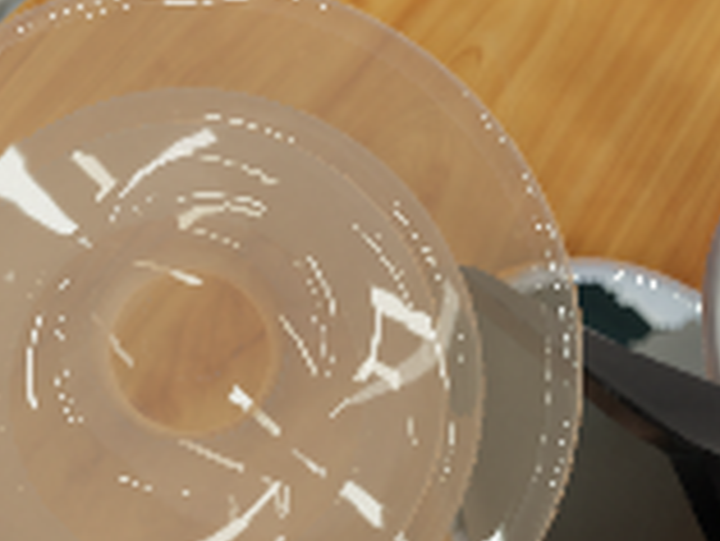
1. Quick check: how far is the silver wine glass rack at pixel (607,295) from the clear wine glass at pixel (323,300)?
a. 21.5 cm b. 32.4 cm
b. 32.4 cm
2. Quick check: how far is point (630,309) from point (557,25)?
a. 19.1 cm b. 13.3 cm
b. 13.3 cm
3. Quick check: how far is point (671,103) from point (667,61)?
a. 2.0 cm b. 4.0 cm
a. 2.0 cm
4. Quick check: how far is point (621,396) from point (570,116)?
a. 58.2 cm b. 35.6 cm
b. 35.6 cm
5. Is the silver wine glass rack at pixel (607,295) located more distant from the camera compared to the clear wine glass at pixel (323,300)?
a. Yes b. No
a. Yes
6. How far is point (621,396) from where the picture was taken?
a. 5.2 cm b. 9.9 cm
b. 9.9 cm
